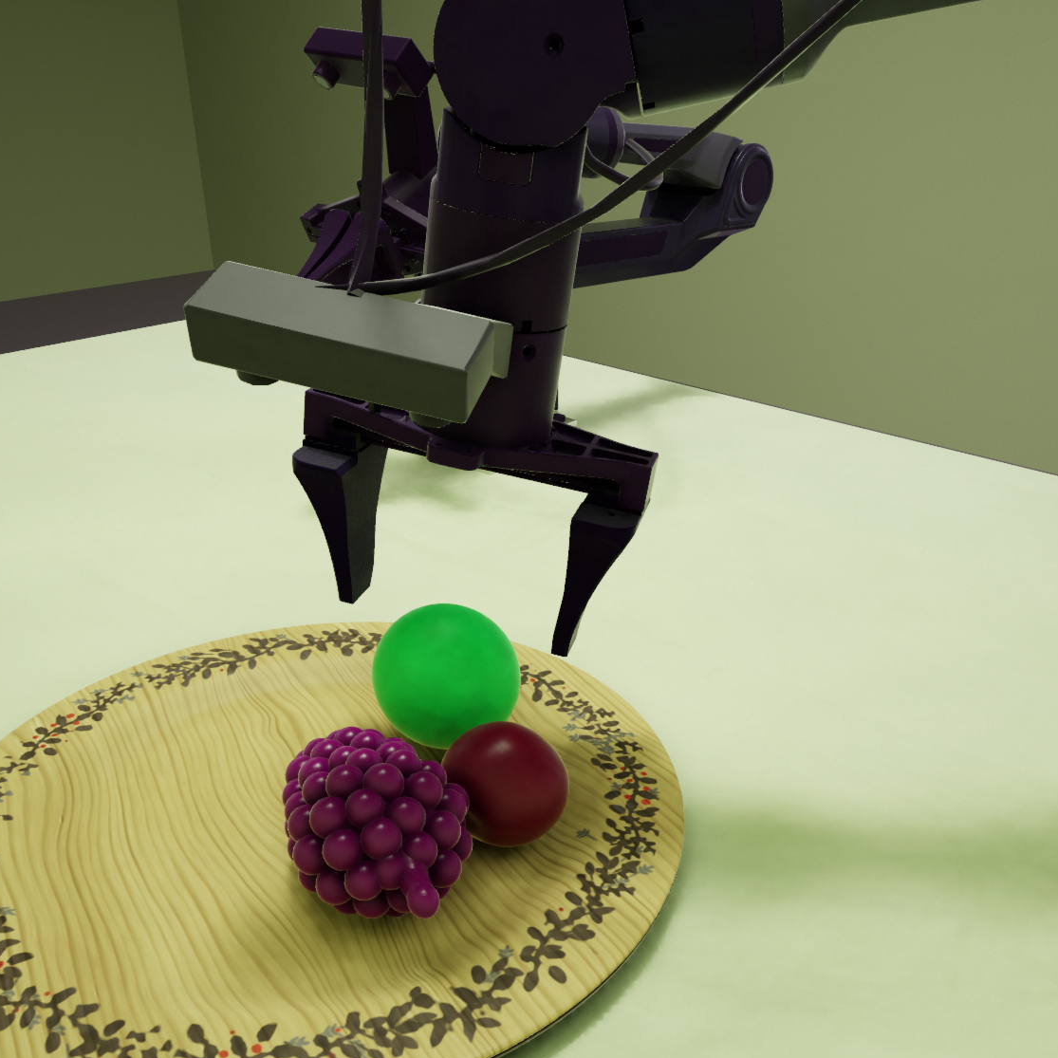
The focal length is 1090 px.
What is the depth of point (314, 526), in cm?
75.4
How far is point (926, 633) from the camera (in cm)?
62.2
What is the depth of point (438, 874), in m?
0.391
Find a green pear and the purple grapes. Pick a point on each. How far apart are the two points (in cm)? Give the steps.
Green pear: pixel (472, 679), depth ≈ 47.1 cm
Purple grapes: pixel (358, 816), depth ≈ 38.3 cm
Offset in the image plane ≈ 5.3 cm
Depth offset = 47.1 − 38.3 = 8.8 cm
Straight-line distance = √(offset in the image plane² + depth offset²) = √(5.3² + 8.8²) = 10.3 cm
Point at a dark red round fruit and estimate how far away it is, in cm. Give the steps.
Pixel: (528, 796)
Opposite edges: (486, 723), (532, 841)
Span in pixels = √((532 − 486)² + (841 − 723)²) = 127 px
Actual span ≈ 5.0 cm
Depth = focal length × actual span / span in pixels = 1090 × 5.0 / 127 = 42.9 cm
